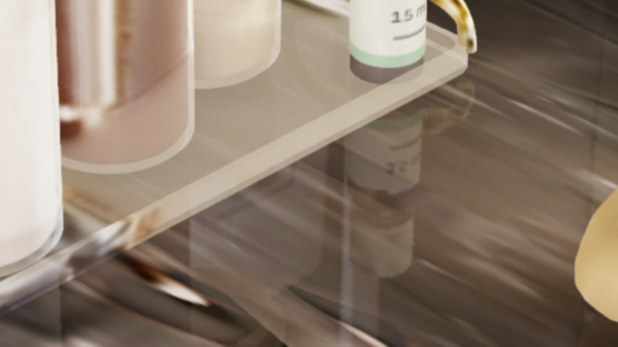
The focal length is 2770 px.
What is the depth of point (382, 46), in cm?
95.6
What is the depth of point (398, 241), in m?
0.885
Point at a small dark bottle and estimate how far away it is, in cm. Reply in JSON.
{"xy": [400, 22], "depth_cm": 95.2}
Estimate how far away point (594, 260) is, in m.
0.802
